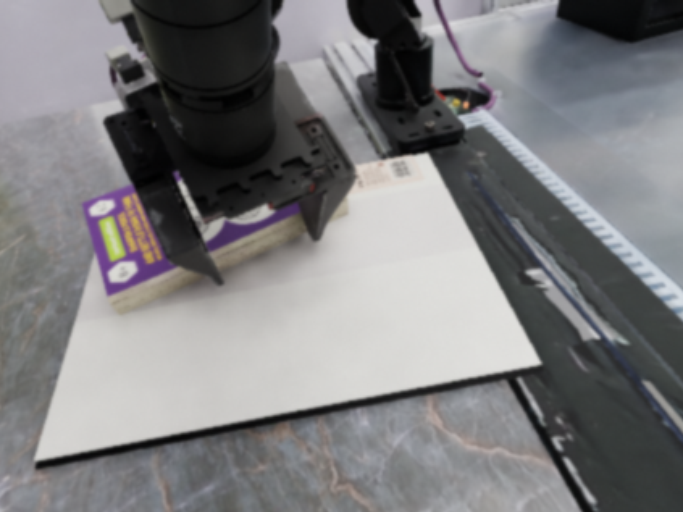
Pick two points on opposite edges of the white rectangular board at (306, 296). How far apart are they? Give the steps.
Real size ≈ 30.4 cm
Endpoints: (69, 342), (485, 262)
Size in pixels = √((485 - 69)² + (342 - 262)²) = 424 px
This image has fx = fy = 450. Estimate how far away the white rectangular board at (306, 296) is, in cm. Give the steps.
Depth = focal length · real size / size in pixels = 450 · 30.4 / 424 = 32.3 cm
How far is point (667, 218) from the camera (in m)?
0.340
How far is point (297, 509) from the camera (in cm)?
22.9
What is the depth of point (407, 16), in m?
0.421
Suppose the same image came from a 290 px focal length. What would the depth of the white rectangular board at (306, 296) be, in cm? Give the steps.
Depth = focal length · real size / size in pixels = 290 · 30.4 / 424 = 20.8 cm
